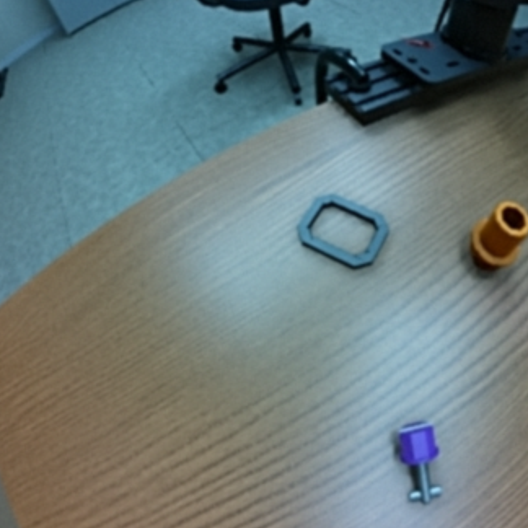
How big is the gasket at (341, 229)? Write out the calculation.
True size ≈ 5.8 cm
Opposite edges: (306, 213), (381, 248)
Apparent size = √((381 - 306)² + (248 - 213)²) = 83 px
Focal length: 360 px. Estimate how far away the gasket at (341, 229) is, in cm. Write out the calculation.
Distance = focal length × true size / apparent size = 360 × 5.8 / 83 = 25.2 cm
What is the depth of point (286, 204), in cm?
26.3
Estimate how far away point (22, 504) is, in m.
0.197
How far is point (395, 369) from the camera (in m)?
0.214
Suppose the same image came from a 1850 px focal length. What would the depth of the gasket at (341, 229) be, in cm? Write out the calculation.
Distance = focal length × true size / apparent size = 1850 × 5.8 / 83 = 129.3 cm
